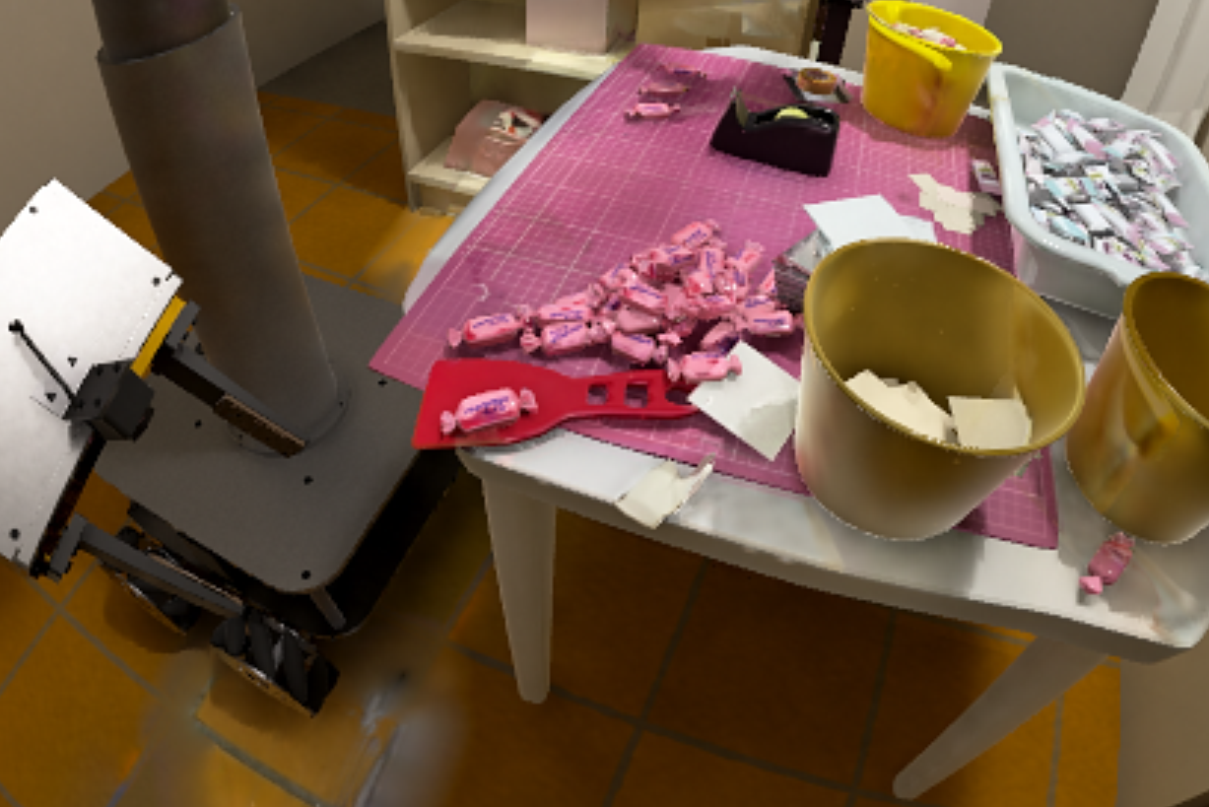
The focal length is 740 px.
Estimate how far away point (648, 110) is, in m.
0.720
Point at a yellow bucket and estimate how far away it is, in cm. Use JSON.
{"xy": [917, 90], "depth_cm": 72.5}
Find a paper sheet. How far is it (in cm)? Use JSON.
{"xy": [767, 388], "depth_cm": 47.1}
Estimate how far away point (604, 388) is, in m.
0.459
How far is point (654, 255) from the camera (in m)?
0.506
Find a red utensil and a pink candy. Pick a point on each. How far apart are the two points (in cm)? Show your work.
Red utensil: pixel (563, 394), depth ≈ 45.0 cm
Pink candy: pixel (492, 415), depth ≈ 42.2 cm
Offset across the image ≈ 4.0 cm
Depth offset = 45.0 − 42.2 = 2.8 cm
Total distance = √(offset across the image² + depth offset²) = √(4.0² + 2.8²) = 4.9 cm
